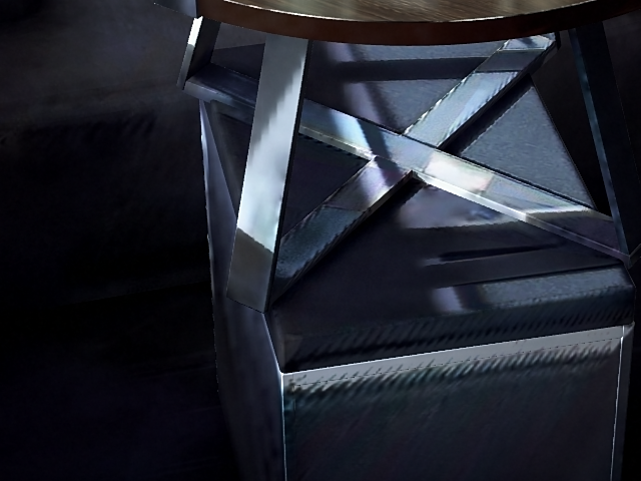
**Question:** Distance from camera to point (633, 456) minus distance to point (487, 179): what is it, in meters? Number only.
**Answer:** 0.53

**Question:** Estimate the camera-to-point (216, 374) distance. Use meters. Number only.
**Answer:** 3.17

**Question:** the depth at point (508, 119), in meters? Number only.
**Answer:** 2.61

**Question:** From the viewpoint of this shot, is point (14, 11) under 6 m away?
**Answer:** yes

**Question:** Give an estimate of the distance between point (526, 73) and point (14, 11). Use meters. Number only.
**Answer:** 0.86

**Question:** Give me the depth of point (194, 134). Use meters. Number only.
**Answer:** 3.13

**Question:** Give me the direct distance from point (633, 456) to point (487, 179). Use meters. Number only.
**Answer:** 0.68

